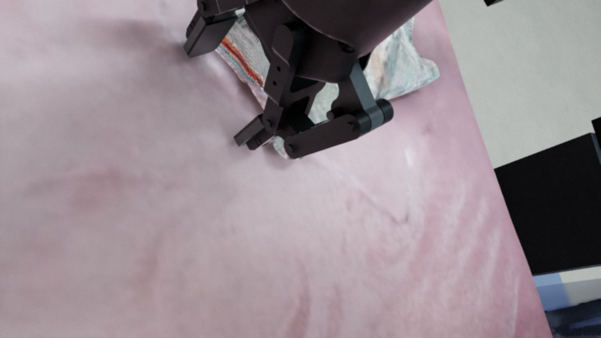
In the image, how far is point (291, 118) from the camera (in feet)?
0.87

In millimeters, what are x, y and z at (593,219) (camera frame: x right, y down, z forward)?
(320, 55, 539)

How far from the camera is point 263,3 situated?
0.23 m

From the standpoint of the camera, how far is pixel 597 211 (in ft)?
1.76

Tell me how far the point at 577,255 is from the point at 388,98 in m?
0.34

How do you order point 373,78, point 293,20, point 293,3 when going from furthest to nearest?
point 373,78 → point 293,20 → point 293,3

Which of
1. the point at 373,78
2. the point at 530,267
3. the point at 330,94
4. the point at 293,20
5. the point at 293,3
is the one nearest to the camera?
the point at 293,3

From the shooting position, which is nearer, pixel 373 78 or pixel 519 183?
pixel 373 78

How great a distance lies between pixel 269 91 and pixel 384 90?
0.14 m

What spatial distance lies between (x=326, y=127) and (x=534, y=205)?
1.510ft

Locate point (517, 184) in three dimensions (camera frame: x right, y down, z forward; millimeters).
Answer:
(272, 20, 620)

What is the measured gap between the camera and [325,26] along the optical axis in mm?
188

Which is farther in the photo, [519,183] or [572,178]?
[519,183]

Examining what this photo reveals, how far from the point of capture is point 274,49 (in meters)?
0.23

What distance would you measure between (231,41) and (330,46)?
0.413 ft

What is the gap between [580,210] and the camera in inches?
21.70

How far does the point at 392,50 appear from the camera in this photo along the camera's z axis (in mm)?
360

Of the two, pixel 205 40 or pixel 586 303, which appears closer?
pixel 205 40

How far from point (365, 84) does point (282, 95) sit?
0.04 meters

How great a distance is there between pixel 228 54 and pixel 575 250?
45.6cm

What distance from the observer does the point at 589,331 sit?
0.57 metres

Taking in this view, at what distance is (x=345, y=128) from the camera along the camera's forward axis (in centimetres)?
22.2

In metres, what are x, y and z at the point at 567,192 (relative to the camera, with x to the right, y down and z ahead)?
(0.305, 0.027, 0.565)
